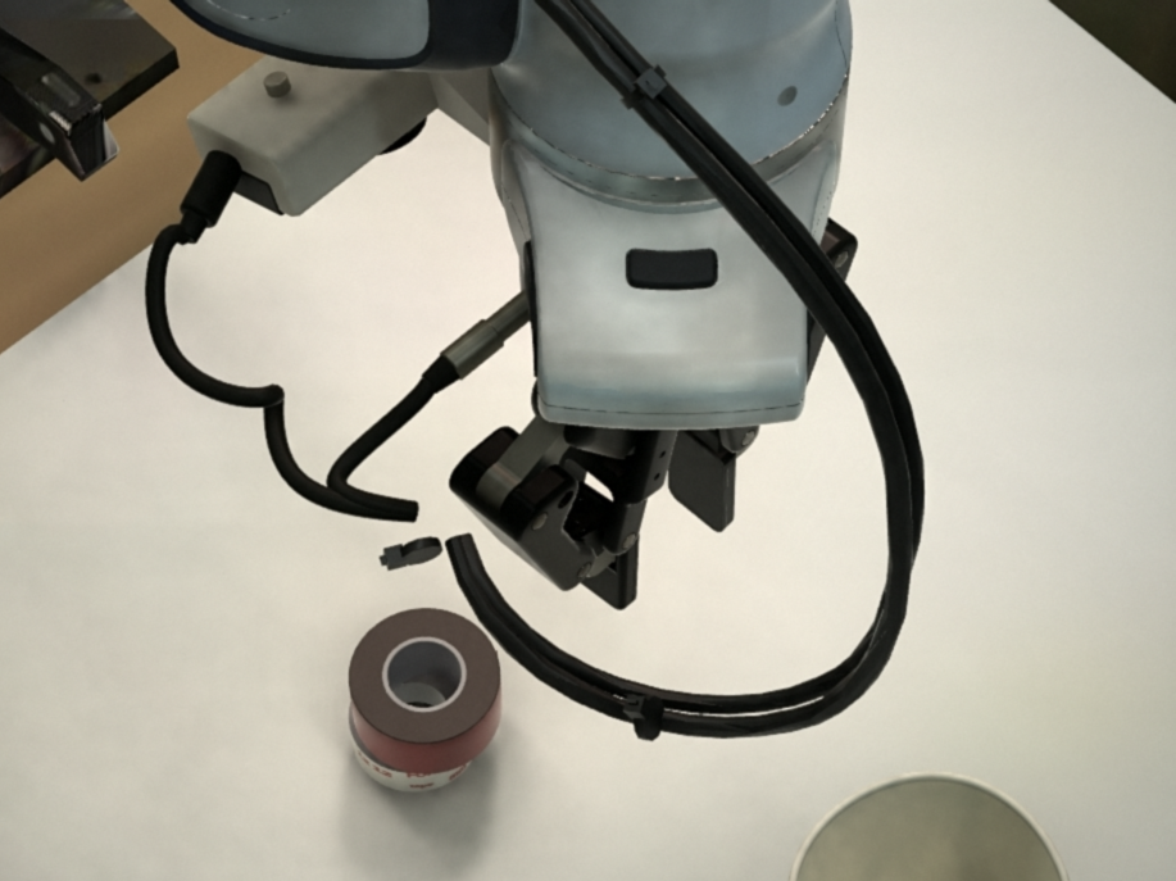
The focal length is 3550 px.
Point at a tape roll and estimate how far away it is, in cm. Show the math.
Position in the image: (468, 718)
Edges: (421, 607), (429, 774)
Apparent span = sqrt((429 - 421)^2 + (774 - 607)^2) = 167 px
Physical span ≈ 5.8 cm
Depth = focal length * physical span / apparent span = 3550 * 5.8 / 167 = 123.3 cm
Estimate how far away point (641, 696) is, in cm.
84.4
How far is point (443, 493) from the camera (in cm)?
131.6
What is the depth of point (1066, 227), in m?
1.367
